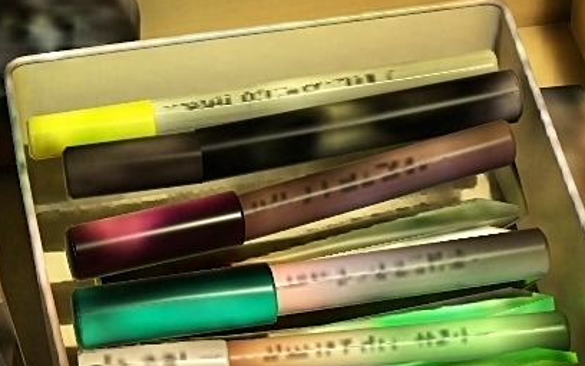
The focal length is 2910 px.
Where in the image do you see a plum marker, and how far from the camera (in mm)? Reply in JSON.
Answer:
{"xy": [314, 193], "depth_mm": 829}

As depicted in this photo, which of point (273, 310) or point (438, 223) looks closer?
point (273, 310)

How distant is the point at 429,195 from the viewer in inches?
35.37

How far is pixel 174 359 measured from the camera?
80.4 centimetres

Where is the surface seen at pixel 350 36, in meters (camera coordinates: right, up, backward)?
(0.018, 0.044, -0.880)

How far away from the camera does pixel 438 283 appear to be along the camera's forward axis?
81.1cm

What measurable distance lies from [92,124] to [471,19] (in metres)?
0.12

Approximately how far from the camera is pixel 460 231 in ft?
2.80

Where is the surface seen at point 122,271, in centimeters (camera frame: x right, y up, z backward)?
(-4.8, -2.5, -82.6)

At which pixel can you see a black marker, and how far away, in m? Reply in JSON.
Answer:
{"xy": [175, 162], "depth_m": 0.838}

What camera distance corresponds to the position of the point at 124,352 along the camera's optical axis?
31.69 inches

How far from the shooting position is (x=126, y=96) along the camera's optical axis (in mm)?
876

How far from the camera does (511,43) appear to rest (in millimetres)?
874

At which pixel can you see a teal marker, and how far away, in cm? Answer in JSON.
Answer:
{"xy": [200, 293], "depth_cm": 80.1}

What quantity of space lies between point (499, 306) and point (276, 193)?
2.81 inches

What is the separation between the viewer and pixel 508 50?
0.88 meters

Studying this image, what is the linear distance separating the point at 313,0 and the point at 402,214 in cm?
10.9

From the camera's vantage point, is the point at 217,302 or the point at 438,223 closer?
the point at 217,302

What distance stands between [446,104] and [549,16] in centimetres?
12.9
